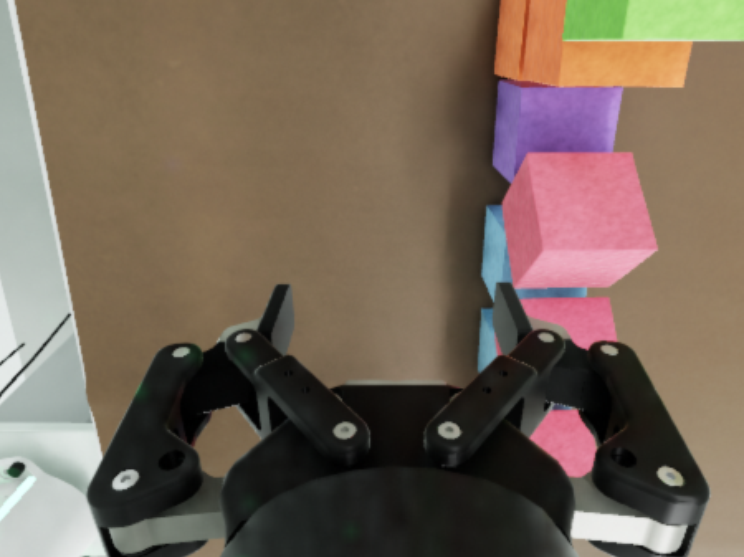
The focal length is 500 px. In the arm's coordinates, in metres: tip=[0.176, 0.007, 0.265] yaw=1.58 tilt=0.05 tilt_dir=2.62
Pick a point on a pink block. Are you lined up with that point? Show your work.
Pink block: at (604, 233)
Going straight down, the gripper lands at: (385, 183)
Error right in the picture ≈ 0.114 m
Error up in the picture ≈ 0.006 m (as if seen from straight overhead; perspective puts the point's pixel below the landing spot)
Picture right, in the arm's axes = (cos(yaw), sin(yaw)) = (cos(1.58), sin(1.58)) = (-0.009, 1.000)
Picture up, in the arm's axes = (-sin(yaw), cos(yaw)) = (-1.000, -0.009)
Move = error right · picture right + error up · picture up = 0.114 · (-0.009, 1.000) + 0.006 · (-1.000, -0.009) = (-0.007, 0.114) m
Target = tip + move = (0.176, 0.007) + (-0.007, 0.114) = (0.169, 0.121) m
Distance to move = √((-0.007)² + 0.114²) = 0.114 m
Lined up (within 0.02 m)? 0.114 ≥ 0.02, so no
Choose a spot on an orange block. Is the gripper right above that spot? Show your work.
Orange block: at (564, 58)
Going straight down, the gripper lands at: (385, 183)
Error right in the picture ≈ 0.082 m
Error up in the picture ≈ 0.093 m
Picture right, in the arm's axes = (cos(yaw), sin(yaw)) = (cos(1.58), sin(1.58)) = (-0.009, 1.000)
Picture up, in the arm's axes = (-sin(yaw), cos(yaw)) = (-1.000, -0.009)
Move = error right · picture right + error up · picture up = 0.082 · (-0.009, 1.000) + 0.093 · (-1.000, -0.009) = (-0.094, 0.081) m
Target = tip + move = (0.176, 0.007) + (-0.094, 0.081) = (0.082, 0.088) m
Distance to move = √((-0.094)² + 0.081²) = 0.124 m
Lined up (within 0.02 m)? 0.124 ≥ 0.02, so no
